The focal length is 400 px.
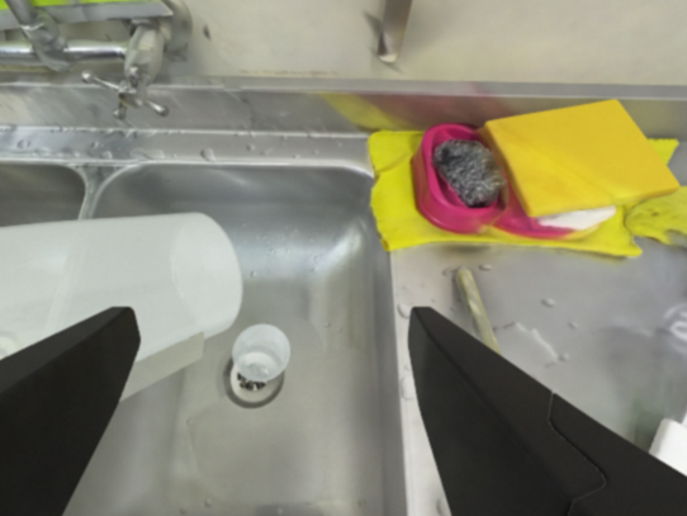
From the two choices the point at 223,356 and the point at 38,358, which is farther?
the point at 223,356

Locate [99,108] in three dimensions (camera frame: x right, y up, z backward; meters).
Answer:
(-0.272, 0.167, -0.427)

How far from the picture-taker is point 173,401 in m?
0.477

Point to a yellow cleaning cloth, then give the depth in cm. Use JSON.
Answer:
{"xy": [398, 192], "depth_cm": 43.5}

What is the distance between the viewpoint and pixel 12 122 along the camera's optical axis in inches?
17.30

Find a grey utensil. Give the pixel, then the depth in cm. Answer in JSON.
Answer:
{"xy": [672, 439], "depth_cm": 31.9}

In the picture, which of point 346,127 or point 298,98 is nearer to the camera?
point 298,98

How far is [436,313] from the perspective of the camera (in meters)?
0.084

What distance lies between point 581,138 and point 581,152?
0.62 inches

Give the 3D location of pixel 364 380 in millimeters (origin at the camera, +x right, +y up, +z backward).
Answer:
(24, -145, -473)

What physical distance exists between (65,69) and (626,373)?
1.856 ft

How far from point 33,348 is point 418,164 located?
39.9cm

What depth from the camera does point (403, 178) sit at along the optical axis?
0.443 meters

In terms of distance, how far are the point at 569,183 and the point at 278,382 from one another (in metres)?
0.393

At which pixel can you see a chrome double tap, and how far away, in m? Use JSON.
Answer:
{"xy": [27, 51], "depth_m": 0.326}

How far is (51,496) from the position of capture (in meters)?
0.063

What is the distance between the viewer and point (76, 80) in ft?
1.330

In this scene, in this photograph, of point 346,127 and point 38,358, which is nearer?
point 38,358

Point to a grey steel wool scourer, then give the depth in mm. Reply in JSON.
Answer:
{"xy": [463, 162], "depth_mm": 402}

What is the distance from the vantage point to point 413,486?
1.046 feet

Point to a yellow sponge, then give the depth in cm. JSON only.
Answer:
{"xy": [540, 162], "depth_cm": 40.1}

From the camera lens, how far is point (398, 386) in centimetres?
35.5
